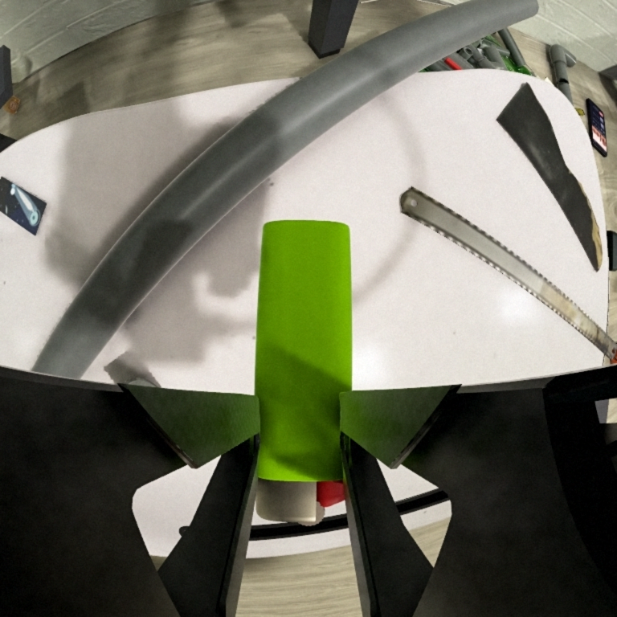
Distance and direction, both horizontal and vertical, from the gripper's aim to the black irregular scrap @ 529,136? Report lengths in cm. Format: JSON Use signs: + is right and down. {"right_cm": 17.3, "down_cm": -15.9}
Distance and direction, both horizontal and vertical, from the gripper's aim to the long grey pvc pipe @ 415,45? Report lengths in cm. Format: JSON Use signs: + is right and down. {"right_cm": 6.4, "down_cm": -18.0}
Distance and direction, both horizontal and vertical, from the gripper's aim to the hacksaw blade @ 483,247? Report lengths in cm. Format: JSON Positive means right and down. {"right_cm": 11.7, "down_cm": -6.5}
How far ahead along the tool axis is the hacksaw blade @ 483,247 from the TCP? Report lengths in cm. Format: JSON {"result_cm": 10.5}
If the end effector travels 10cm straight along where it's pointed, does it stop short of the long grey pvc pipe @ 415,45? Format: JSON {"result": false}
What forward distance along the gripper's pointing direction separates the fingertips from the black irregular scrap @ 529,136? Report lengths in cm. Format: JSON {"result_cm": 10.1}
